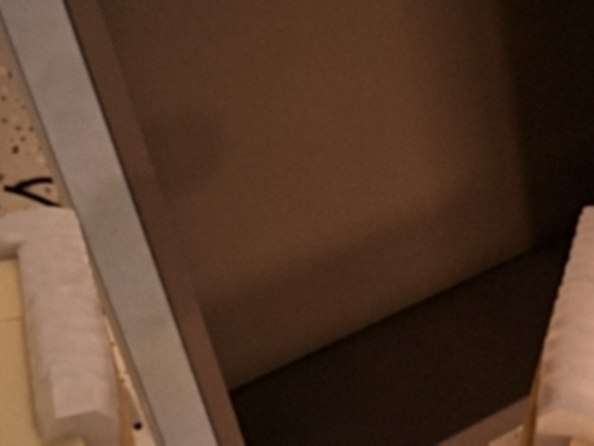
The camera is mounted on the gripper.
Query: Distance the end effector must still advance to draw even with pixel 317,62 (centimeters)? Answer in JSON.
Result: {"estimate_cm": 20.4}
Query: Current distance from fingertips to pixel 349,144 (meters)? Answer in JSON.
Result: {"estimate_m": 0.222}
